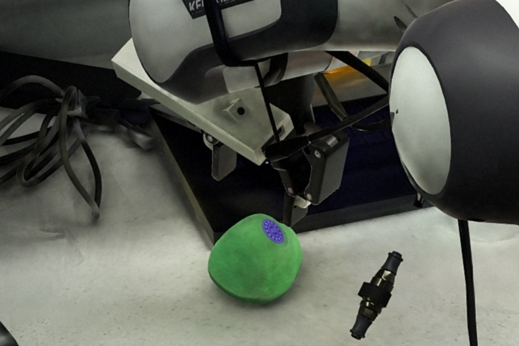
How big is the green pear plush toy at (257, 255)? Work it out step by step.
Real size: about 7.0 cm
Opposite edges: (234, 297), (277, 221)
Apparent size = sqrt((277 - 234)^2 + (297 - 221)^2) = 87 px
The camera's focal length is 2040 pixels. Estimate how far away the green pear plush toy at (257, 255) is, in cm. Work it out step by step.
Distance from the camera = focal length * real size / apparent size = 2040 * 7.0 / 87 = 164.1 cm
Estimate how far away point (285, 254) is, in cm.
162.3
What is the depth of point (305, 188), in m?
1.509
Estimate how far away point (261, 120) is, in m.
1.368
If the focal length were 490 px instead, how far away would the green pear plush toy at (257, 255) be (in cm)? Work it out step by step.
Distance from the camera = focal length * real size / apparent size = 490 * 7.0 / 87 = 39.4 cm
